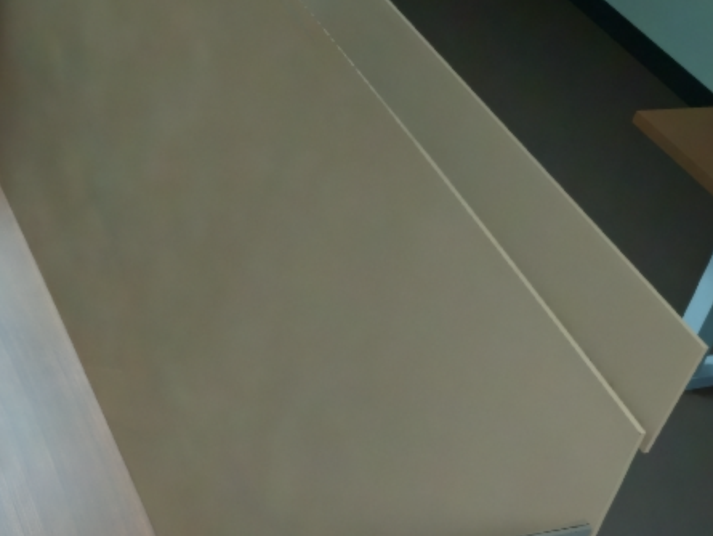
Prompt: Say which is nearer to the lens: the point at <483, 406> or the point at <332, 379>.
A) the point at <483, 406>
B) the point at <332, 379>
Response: A

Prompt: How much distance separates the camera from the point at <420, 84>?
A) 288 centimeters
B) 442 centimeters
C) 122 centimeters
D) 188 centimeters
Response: C

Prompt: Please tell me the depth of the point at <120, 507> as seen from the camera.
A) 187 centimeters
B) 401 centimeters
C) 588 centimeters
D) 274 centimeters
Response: A

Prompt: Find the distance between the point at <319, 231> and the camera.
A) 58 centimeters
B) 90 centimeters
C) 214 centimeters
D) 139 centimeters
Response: D

